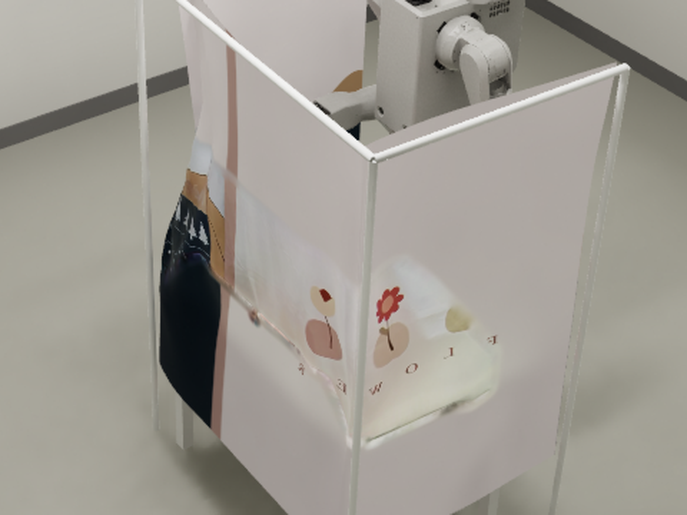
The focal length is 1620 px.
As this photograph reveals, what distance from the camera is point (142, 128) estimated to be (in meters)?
4.652

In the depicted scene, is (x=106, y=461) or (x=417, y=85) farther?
(x=106, y=461)

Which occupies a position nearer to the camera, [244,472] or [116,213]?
[244,472]

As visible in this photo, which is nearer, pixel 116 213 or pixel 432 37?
pixel 432 37

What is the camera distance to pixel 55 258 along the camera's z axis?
19.977 feet

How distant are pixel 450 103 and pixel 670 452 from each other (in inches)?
59.95

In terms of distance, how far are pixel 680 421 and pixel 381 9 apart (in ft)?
6.193

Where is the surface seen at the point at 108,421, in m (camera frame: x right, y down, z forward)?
(-0.780, 0.543, 5.392)

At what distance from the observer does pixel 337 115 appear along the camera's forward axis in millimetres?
4820

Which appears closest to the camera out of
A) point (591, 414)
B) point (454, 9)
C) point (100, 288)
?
point (454, 9)

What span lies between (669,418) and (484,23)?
1.691 m

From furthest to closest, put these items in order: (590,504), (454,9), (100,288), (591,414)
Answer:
1. (100,288)
2. (591,414)
3. (590,504)
4. (454,9)

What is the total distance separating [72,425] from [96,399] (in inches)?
5.68

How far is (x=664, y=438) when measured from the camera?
213.67 inches

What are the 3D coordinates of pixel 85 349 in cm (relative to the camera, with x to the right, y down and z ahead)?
(-90.1, 32.2, 567.7)

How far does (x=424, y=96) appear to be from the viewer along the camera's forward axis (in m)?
4.569

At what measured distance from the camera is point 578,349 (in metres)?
4.565

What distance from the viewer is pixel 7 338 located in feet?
18.734

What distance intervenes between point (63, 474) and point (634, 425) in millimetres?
1902

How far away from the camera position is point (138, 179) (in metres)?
6.524

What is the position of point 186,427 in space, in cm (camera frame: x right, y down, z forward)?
(-50.6, 54.8, 524.7)

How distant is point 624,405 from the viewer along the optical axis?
5.552 meters

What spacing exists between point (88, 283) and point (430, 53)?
2.005m
